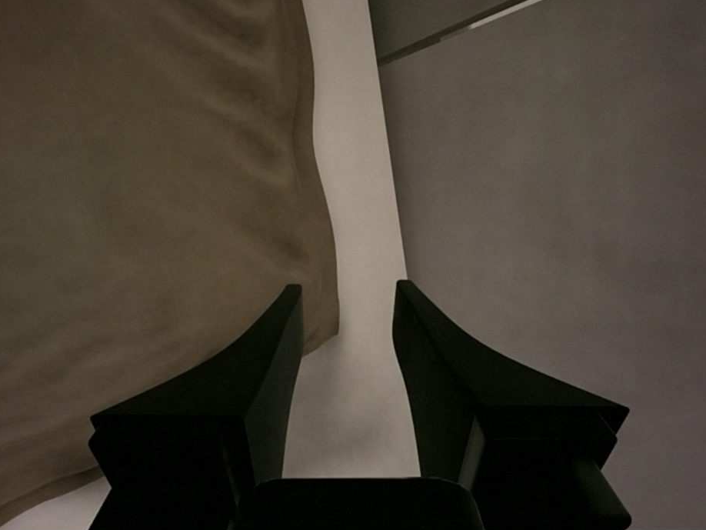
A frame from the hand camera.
Input: State how much farther from the camera the point at (464, 178) is than the point at (617, 366). I need it in meters. Format: JSON
Output: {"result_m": 0.030}
Input: depth of the point at (549, 53)
I need it in meters. Format: JSON
Output: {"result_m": 0.118}
Input: Distance from camera to the point at (397, 328): does it exceed 0.18 m? Format: JSON
Output: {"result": false}
Input: How far is the point at (450, 391) from me, looking through this camera? I need it in meters. Format: JSON
Output: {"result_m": 0.067}
